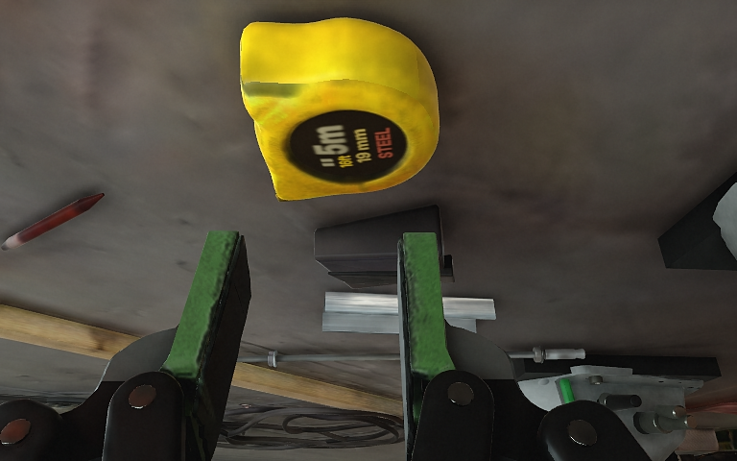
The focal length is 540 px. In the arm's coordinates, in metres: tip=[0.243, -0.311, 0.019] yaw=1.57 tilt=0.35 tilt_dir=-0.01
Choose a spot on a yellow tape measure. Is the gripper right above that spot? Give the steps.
Yellow tape measure: at (346, 108)
Where the gripper would land: (331, 74)
Gap right in the picture ≈ 0.004 m
Gap up in the picture ≈ -0.009 m
Picture right, in the arm's axes = (cos(yaw), sin(yaw)) = (cos(1.57), sin(1.57)) = (0.001, 1.000)
Picture up, in the arm's axes = (-sin(yaw), cos(yaw)) = (-1.000, 0.001)
Move = gap right * picture right + gap up * picture up = 0.004 * (0.001, 1.000) + (-0.009) * (-1.000, 0.001) = (0.009, 0.004) m
Target = tip + move = (0.243, -0.311) + (0.009, 0.004) = (0.252, -0.307) m
Length of the move = sqrt(0.009^2 + 0.004^2) = 0.010 m
Lined up (within 0.02 m)? 0.010 < 0.02, so yes
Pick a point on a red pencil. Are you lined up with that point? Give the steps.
Red pencil: at (72, 212)
Where the gripper would land: (331, 74)
Gap right in the picture ≈ -0.145 m
Gap up in the picture ≈ -0.122 m
Picture right, in the arm's axes = (cos(yaw), sin(yaw)) = (cos(1.57), sin(1.57)) = (0.001, 1.000)
Picture up, in the arm's axes = (-sin(yaw), cos(yaw)) = (-1.000, 0.001)
Move = gap right * picture right + gap up * picture up = -0.145 * (0.001, 1.000) + (-0.122) * (-1.000, 0.001) = (0.122, -0.145) m
Target = tip + move = (0.243, -0.311) + (0.122, -0.145) = (0.365, -0.456) m
Length of the move = sqrt(0.122^2 + (-0.145)^2) = 0.189 m
Lined up (within 0.02 m)? 0.189 >= 0.02, so no
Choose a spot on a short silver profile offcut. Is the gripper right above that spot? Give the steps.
Short silver profile offcut: at (359, 305)
Where the gripper would land: (331, 74)
Gap right in the picture ≈ 0.003 m
Gap up in the picture ≈ -0.249 m
Picture right, in the arm's axes = (cos(yaw), sin(yaw)) = (cos(1.57), sin(1.57)) = (0.001, 1.000)
Picture up, in the arm's axes = (-sin(yaw), cos(yaw)) = (-1.000, 0.001)
Move = gap right * picture right + gap up * picture up = 0.003 * (0.001, 1.000) + (-0.249) * (-1.000, 0.001) = (0.249, 0.003) m
Target = tip + move = (0.243, -0.311) + (0.249, 0.003) = (0.492, -0.308) m
Length of the move = sqrt(0.249^2 + 0.003^2) = 0.249 m
Lined up (within 0.02 m)? 0.249 >= 0.02, so no
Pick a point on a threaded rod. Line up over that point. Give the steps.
Threaded rod: at (276, 358)
Where the gripper would land: (331, 74)
Gap right in the picture ≈ -0.080 m
Gap up in the picture ≈ -0.401 m
Picture right, in the arm's axes = (cos(yaw), sin(yaw)) = (cos(1.57), sin(1.57)) = (0.001, 1.000)
Picture up, in the arm's axes = (-sin(yaw), cos(yaw)) = (-1.000, 0.001)
Move = gap right * picture right + gap up * picture up = -0.080 * (0.001, 1.000) + (-0.401) * (-1.000, 0.001) = (0.401, -0.080) m
Target = tip + move = (0.243, -0.311) + (0.401, -0.080) = (0.644, -0.391) m
Length of the move = sqrt(0.401^2 + (-0.080)^2) = 0.409 m
Lined up before the move (within 0.02 m)? 0.409 >= 0.02, so no
